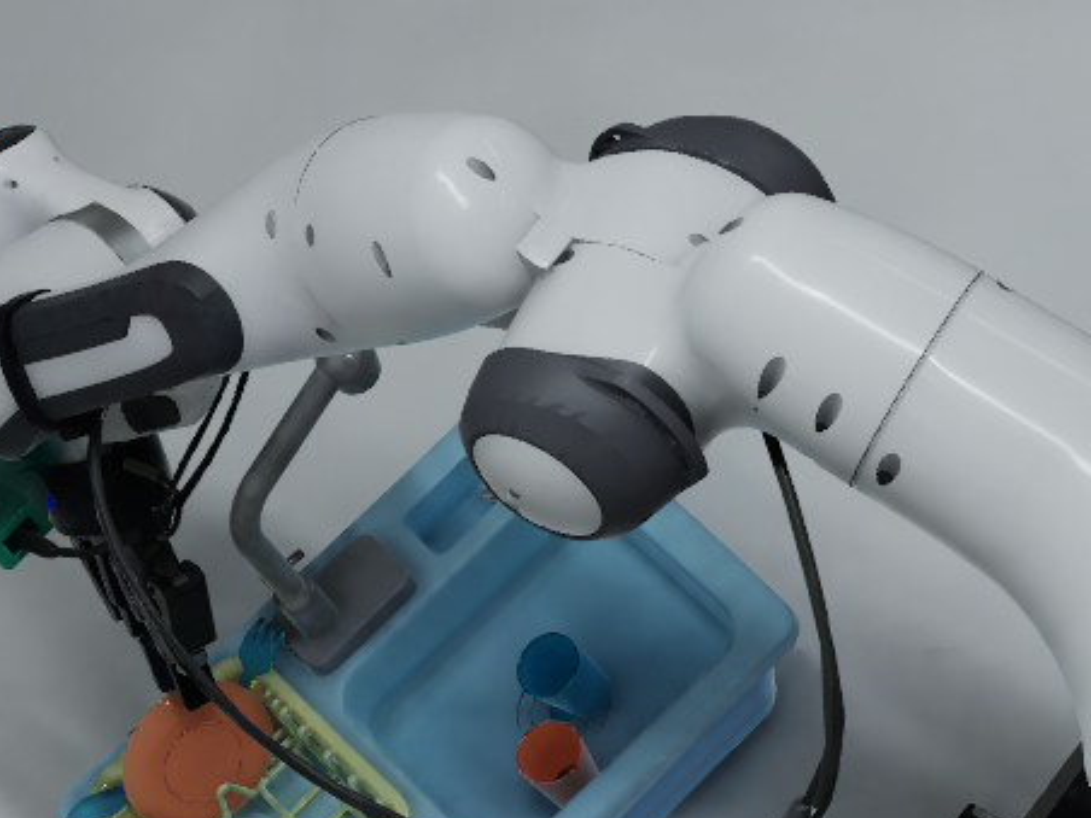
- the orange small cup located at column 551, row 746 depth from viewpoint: 2.27 m
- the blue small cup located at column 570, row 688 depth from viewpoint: 2.27 m
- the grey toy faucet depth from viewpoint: 2.31 m
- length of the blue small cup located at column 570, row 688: 0.06 m
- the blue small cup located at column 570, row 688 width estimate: 0.04 m
